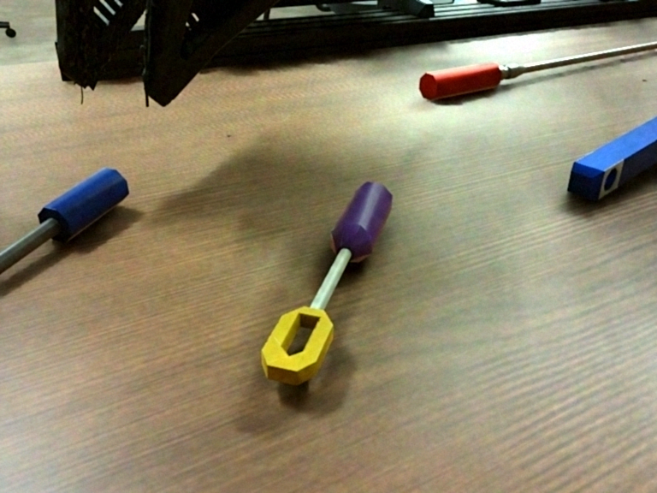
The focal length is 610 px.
Estimate how far from the lens the blue handled rod near <91, 206> is.
Answer:
0.226 m
So how far away from us is the spot at <376, 480> in this picture?
Answer:
0.137 m
Give me the depth of the spot at <137, 183>.
Answer:
0.270 m
The spot at <615, 7> — depth?
Answer:
0.643 m
